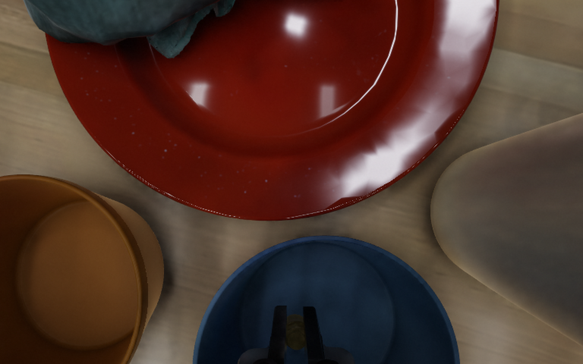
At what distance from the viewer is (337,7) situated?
0.174 metres

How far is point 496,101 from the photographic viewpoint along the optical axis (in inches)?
6.90

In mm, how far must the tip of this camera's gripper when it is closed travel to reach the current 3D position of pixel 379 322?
58

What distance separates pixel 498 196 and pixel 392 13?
0.434 ft

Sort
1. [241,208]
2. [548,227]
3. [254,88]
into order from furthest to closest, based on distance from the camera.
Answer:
[254,88]
[241,208]
[548,227]

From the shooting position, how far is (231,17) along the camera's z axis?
17.4 cm

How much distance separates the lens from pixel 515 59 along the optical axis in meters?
0.176

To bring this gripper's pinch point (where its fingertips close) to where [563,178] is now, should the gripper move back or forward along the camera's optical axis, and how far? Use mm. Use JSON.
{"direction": "back", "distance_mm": 67}

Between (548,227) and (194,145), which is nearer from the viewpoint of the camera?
(548,227)

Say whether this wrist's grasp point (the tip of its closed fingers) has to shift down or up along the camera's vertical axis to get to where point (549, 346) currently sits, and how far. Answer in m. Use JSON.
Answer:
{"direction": "down", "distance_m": 0.027}

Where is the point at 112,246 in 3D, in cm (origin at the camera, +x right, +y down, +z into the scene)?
(-11.3, 4.1, 17.4)

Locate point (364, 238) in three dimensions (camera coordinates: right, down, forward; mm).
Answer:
(47, 36, 175)

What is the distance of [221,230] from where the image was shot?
0.177 metres

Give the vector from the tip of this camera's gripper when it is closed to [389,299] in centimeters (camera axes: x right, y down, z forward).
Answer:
(5.9, -0.3, 2.3)

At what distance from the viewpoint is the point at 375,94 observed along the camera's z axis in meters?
0.172

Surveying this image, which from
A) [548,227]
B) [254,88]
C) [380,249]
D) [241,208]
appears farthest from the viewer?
[254,88]

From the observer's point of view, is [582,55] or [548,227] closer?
[548,227]

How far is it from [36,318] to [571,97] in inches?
14.41

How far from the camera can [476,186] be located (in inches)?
4.87

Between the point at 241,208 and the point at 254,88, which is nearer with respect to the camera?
the point at 241,208

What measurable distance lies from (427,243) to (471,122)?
8.2 centimetres

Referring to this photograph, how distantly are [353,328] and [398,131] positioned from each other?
12.2 centimetres

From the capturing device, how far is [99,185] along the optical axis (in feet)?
0.588

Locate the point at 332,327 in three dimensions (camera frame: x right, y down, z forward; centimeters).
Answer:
(2.6, 9.0, 17.0)

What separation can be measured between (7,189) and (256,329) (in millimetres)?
154

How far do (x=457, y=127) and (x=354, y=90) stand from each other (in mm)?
70

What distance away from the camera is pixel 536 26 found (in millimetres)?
176
